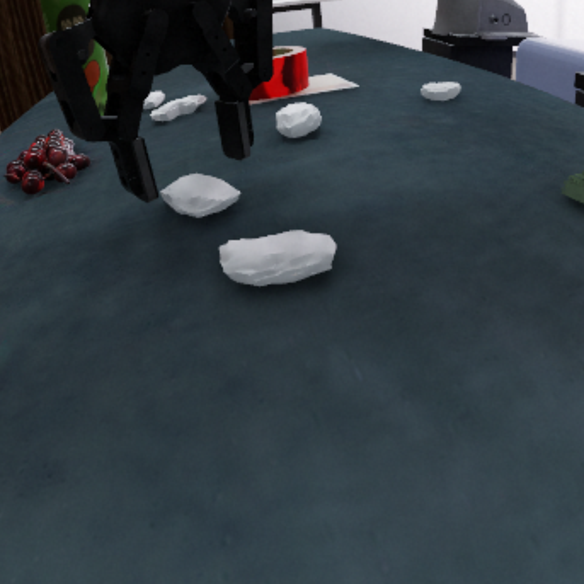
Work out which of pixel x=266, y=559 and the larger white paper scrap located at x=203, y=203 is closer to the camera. I'd say pixel x=266, y=559.
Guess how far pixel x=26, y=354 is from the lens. I'd say 187 millimeters.
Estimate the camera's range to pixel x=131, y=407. That's 158 millimeters.
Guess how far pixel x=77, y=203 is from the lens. Roughly 317 millimeters from the viewpoint.
